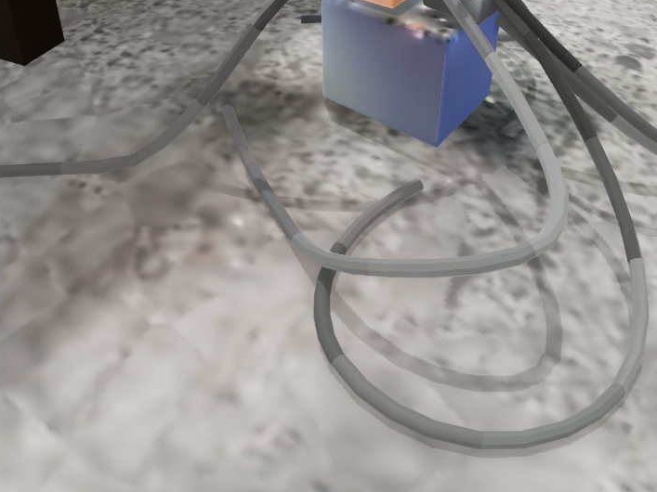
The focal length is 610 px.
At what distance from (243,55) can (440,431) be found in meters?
0.211

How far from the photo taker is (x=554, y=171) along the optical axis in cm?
25.1

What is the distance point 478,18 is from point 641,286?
0.175m

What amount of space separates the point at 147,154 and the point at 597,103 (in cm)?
26.9

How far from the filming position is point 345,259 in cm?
26.4

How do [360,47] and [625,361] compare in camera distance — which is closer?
[625,361]

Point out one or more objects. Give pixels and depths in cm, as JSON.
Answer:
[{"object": "grey cord", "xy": [321, 325], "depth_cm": 26.8}]

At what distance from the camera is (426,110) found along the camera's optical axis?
1.169 feet

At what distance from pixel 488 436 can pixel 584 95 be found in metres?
0.211

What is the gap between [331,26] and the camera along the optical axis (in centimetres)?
36.8

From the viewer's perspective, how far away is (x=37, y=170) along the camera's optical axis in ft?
1.147

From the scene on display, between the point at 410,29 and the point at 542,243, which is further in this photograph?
the point at 410,29

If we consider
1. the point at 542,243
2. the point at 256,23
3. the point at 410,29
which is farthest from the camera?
the point at 410,29

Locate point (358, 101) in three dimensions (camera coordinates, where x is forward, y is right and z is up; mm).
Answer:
(391, 19, 95)

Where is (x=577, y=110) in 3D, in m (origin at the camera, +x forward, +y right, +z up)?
(0.299, 0.133, 0.071)

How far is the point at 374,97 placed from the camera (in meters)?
0.379

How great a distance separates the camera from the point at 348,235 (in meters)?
0.308

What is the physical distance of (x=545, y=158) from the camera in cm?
25.9
